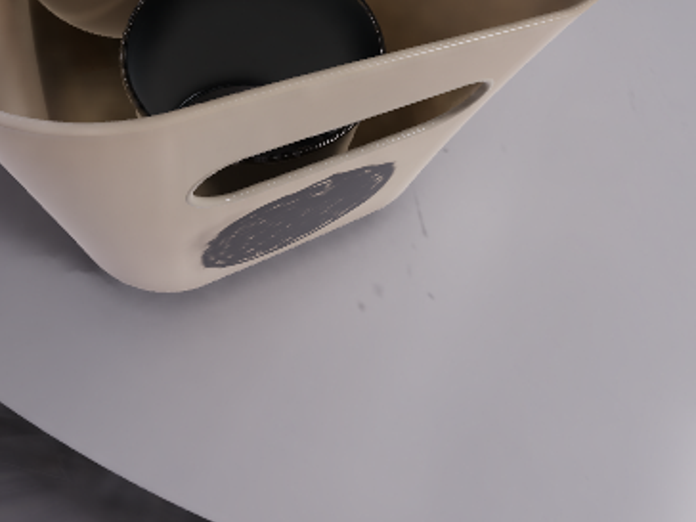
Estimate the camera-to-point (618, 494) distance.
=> It's 22.5 centimetres away.
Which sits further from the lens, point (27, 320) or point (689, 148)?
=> I'd go with point (689, 148).
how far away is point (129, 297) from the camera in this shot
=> Around 21.2 centimetres.
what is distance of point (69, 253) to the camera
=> Depth: 21.2 centimetres.
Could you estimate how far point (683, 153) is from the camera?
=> Roughly 29.9 centimetres from the viewpoint.
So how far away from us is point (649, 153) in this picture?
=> 29.1 centimetres, roughly.
